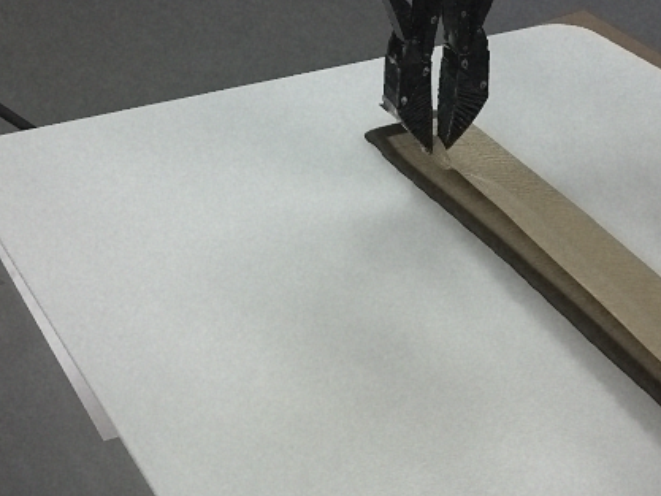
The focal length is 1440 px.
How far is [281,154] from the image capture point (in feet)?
3.649

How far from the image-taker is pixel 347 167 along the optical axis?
109.3 cm

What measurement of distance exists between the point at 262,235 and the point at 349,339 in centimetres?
14.4

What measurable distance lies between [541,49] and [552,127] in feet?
0.532

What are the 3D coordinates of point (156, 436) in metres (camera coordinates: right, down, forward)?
(-0.098, 0.106, 0.807)

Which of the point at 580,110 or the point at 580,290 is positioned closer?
the point at 580,290

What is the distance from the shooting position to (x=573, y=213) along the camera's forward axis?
1008mm

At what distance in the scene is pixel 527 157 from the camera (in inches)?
43.52

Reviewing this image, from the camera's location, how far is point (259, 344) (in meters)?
0.886

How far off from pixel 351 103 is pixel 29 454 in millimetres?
1044

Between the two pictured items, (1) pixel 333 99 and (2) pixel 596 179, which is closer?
(2) pixel 596 179

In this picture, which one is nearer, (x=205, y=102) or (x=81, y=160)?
(x=81, y=160)

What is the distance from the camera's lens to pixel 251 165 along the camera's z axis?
43.15 inches

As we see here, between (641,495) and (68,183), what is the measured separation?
0.509 m

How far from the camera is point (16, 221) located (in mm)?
1023

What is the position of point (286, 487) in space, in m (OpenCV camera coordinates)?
(-0.024, 0.128, 0.769)

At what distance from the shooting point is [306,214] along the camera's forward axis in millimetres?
1029
